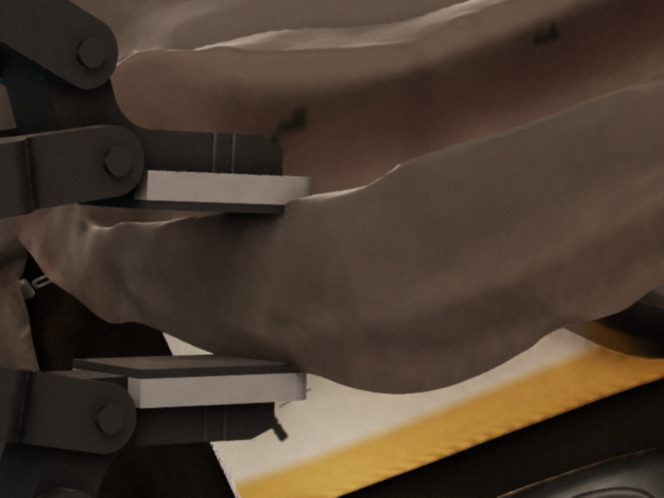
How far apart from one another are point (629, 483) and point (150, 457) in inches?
4.56

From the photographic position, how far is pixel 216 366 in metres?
0.51

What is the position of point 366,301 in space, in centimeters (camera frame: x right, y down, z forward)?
(0.6, 0.9, 49.6)

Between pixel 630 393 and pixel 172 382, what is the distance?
18.1cm

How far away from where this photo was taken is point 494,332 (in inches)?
19.15

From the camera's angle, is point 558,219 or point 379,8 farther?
point 379,8

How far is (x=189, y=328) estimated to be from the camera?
0.53m

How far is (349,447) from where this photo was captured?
0.64 metres

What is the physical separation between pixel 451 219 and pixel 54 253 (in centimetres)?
11.8

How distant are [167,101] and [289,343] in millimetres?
90

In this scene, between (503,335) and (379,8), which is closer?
(503,335)

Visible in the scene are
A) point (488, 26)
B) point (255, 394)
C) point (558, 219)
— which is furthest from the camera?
point (488, 26)

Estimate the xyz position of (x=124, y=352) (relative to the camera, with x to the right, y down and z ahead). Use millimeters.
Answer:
(-47, 23, 661)

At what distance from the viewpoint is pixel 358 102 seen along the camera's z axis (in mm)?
581

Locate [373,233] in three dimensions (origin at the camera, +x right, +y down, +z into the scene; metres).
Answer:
(0.007, -0.003, 0.494)

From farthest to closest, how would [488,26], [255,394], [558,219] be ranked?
1. [488,26]
2. [255,394]
3. [558,219]

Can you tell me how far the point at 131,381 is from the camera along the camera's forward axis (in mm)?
497

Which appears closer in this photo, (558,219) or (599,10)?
(558,219)

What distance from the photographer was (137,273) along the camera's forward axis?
0.55 m

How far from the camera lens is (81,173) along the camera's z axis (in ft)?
1.59

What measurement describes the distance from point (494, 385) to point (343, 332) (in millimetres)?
149

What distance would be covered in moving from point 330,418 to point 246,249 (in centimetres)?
13.3

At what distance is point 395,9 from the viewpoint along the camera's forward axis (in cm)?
60.5
